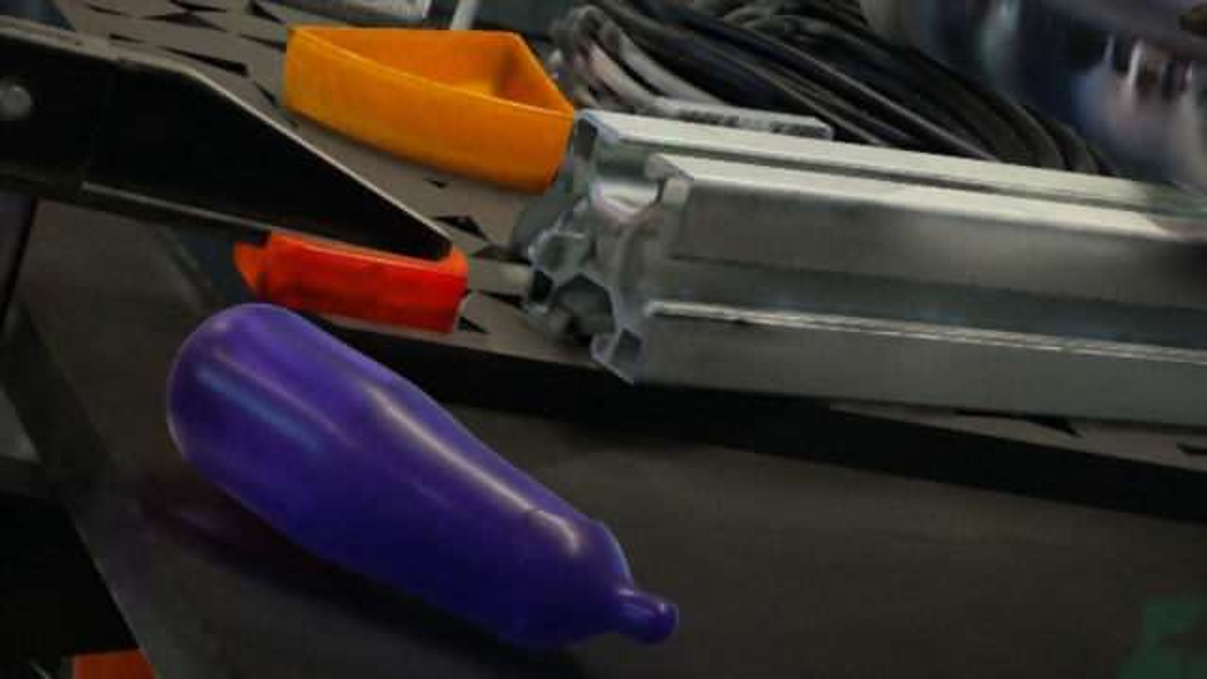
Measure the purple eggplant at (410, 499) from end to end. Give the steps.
Physical span ≈ 7.7 cm
Opposite edges: (181, 347), (607, 631)
Apparent span = √((607 − 181)² + (631 − 347)²) = 512 px
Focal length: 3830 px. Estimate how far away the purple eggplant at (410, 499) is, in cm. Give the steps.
Distance = focal length × physical span / apparent span = 3830 × 7.7 / 512 = 57.6 cm
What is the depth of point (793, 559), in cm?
64.4
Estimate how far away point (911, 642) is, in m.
0.62
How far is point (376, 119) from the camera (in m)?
0.80
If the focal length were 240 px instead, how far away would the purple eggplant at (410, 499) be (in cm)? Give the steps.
Distance = focal length × physical span / apparent span = 240 × 7.7 / 512 = 3.6 cm
